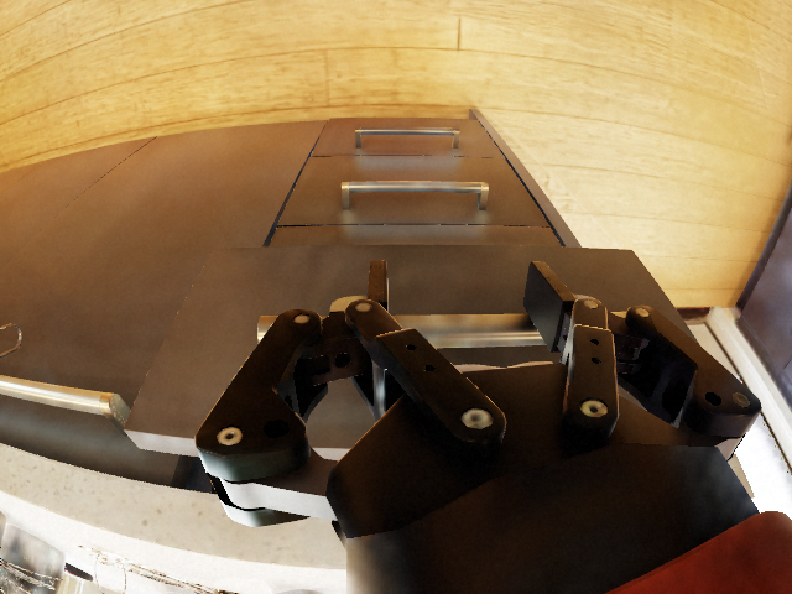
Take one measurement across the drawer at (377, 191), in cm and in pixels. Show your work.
Actual size ≈ 31.1 cm
Edges: (293, 191), (526, 191)
Size in the image = 526 - 293 = 233 px
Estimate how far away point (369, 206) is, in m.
0.475
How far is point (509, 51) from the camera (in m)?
0.787
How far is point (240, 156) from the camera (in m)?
0.628
